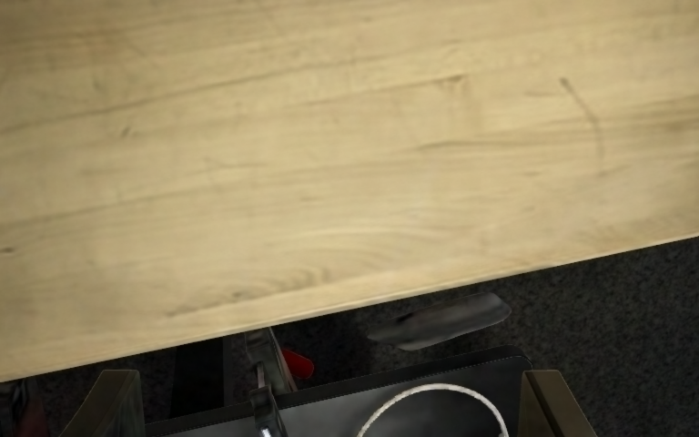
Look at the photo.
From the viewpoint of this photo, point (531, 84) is 47.1 centimetres away.
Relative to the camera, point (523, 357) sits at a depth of 52.7 centimetres.
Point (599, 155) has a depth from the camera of 49.7 centimetres.
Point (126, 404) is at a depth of 12.8 centimetres.
